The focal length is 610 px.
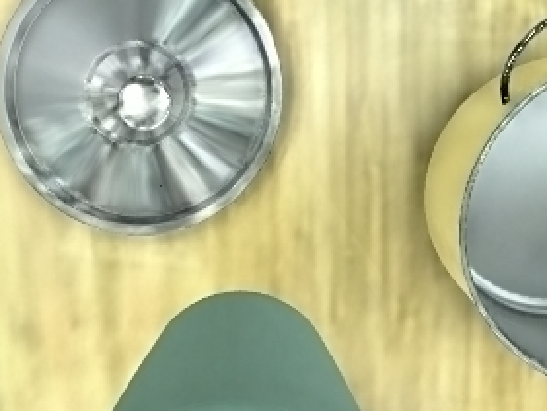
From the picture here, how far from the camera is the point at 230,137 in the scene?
250 millimetres

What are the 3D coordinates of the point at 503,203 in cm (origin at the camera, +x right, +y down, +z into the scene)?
(9.8, -0.2, 26.6)

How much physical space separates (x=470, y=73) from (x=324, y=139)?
0.221ft

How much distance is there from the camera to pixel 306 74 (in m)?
0.251

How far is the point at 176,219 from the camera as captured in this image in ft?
0.840

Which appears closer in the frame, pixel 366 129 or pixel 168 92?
pixel 168 92

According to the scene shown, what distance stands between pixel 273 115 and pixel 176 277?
8.4cm

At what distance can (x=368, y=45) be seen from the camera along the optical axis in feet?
0.818

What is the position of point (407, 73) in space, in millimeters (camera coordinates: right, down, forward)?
(56, -56, 253)

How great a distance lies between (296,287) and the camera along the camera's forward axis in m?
0.274

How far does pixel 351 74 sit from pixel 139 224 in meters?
0.109

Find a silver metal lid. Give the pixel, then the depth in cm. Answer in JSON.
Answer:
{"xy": [133, 59], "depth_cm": 23.9}

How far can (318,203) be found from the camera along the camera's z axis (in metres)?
0.265

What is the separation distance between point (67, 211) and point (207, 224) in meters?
0.059

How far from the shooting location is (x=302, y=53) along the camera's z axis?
24.9cm

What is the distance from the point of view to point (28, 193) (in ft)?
0.854
